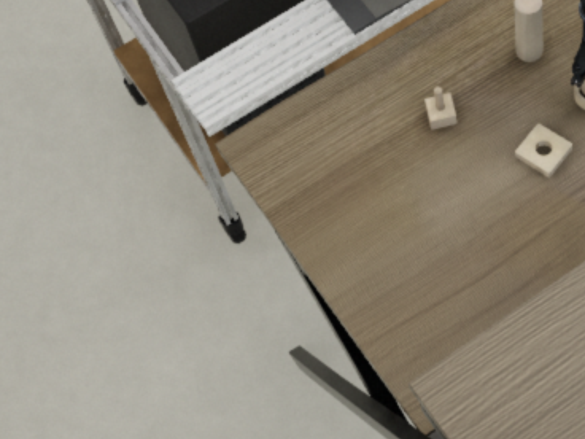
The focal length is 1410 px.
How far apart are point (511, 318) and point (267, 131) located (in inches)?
16.13

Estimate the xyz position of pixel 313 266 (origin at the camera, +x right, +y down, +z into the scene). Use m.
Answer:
(0.022, 0.049, 1.460)

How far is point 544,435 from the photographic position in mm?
1202

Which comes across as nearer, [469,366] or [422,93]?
[469,366]

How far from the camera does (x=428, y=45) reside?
1.564 meters

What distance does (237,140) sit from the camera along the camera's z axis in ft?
5.073

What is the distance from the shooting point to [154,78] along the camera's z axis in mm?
2055

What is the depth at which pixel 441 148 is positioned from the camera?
150.0 centimetres

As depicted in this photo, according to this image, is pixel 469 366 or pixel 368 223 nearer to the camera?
pixel 469 366

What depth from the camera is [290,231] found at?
1483mm

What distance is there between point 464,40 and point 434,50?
0.035 m

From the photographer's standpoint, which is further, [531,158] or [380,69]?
[380,69]

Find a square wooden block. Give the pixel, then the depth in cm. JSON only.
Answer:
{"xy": [561, 150], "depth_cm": 146.3}

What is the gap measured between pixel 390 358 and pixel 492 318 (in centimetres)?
10.9

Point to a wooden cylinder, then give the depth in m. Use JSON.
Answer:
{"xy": [530, 51], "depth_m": 1.514}

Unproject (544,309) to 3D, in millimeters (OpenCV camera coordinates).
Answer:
(226, 81, 1255)

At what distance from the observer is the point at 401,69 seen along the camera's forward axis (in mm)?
1555

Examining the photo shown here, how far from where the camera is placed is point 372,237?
1.464 metres

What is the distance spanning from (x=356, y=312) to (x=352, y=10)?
38.0 cm
